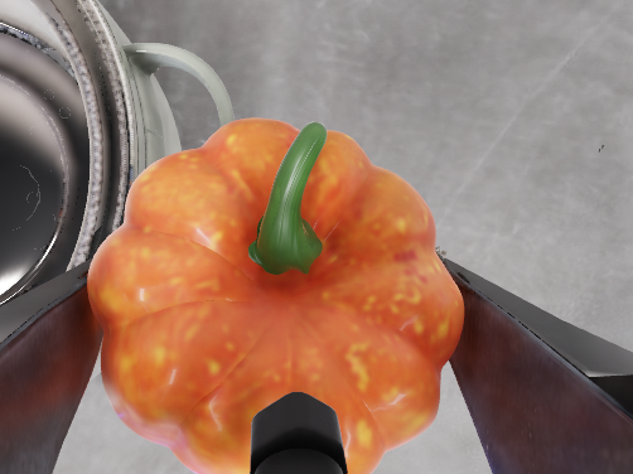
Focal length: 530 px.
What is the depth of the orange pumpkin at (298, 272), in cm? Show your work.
Physical span ≈ 6.8 cm
Edges: (192, 471), (364, 151)
Apparent span = sqrt((364 - 192)^2 + (471 - 151)^2) = 363 px
Depth = focal length * physical span / apparent span = 530 * 6.8 / 363 = 9.9 cm
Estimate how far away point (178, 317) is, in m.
0.094
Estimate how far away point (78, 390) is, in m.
0.110
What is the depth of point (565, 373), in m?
0.080
